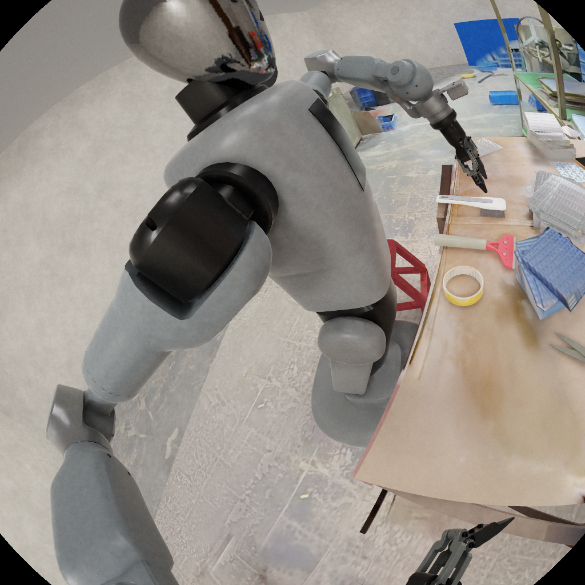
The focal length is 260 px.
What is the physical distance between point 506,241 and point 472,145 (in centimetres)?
23.1

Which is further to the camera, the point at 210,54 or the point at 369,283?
the point at 369,283

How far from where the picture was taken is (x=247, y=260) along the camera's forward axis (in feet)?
0.68

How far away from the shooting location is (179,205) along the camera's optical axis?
0.568 ft

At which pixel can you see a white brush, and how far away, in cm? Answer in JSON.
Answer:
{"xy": [495, 205], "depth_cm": 47.7}

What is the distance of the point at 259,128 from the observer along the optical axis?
21.8cm

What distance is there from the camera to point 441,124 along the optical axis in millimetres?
394

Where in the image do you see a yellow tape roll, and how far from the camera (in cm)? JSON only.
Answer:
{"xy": [459, 269], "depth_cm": 46.8}

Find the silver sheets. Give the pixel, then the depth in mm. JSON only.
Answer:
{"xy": [567, 200], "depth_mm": 354}

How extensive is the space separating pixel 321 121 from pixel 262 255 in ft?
0.61

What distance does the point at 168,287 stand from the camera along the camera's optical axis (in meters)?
0.20

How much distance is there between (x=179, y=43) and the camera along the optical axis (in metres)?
0.17

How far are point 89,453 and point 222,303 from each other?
8.99 inches

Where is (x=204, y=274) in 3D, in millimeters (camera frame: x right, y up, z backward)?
(-68, 14, -194)

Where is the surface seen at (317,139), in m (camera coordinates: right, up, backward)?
(0.028, 0.169, -0.255)

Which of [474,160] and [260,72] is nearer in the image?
[260,72]

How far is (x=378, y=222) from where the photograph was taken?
0.40m

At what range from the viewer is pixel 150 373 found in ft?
0.82

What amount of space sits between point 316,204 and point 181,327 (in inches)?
7.63

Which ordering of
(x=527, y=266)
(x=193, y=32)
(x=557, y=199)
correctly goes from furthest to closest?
(x=557, y=199) → (x=527, y=266) → (x=193, y=32)
